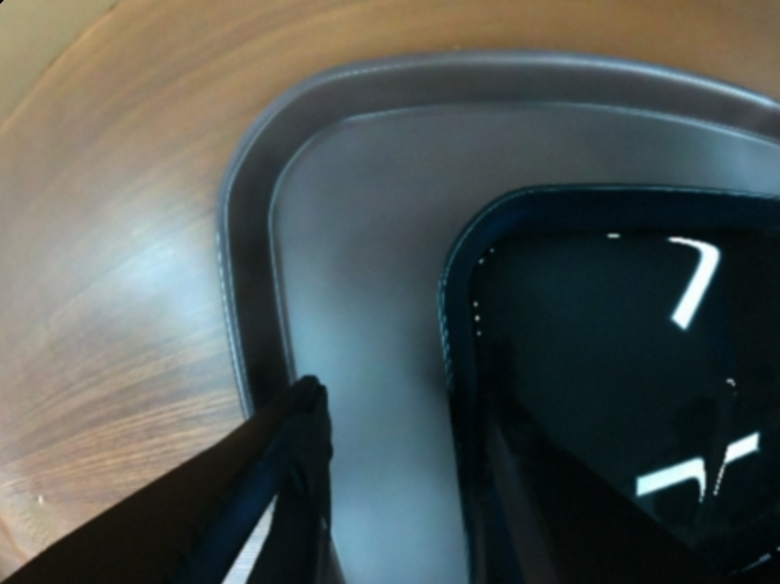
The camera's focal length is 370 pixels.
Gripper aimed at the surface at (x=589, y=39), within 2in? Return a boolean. false
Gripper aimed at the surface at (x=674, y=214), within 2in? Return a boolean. false
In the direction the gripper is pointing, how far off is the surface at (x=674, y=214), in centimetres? roughly 2.5cm
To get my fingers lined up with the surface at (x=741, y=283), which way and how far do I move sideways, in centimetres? 11.9cm right
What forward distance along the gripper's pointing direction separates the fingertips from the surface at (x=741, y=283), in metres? roughly 0.030m
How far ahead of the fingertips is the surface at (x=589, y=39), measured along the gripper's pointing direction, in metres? roughly 0.085m
